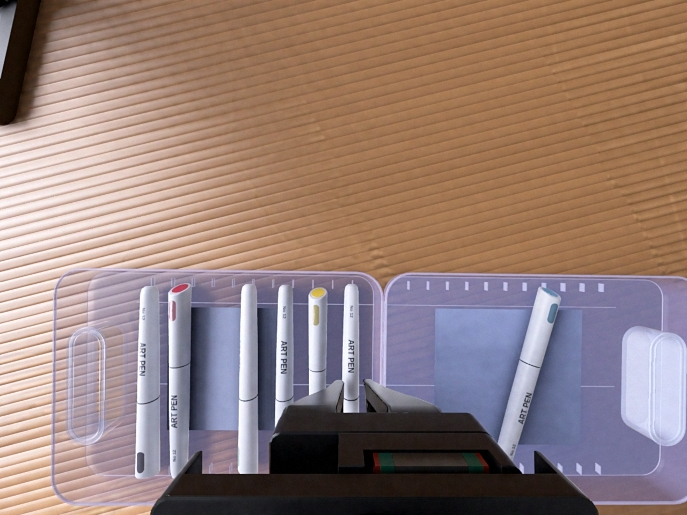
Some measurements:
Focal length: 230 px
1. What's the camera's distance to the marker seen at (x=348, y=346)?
0.153 meters.
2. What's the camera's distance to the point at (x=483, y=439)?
0.065 meters.
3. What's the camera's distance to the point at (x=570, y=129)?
0.169 meters.
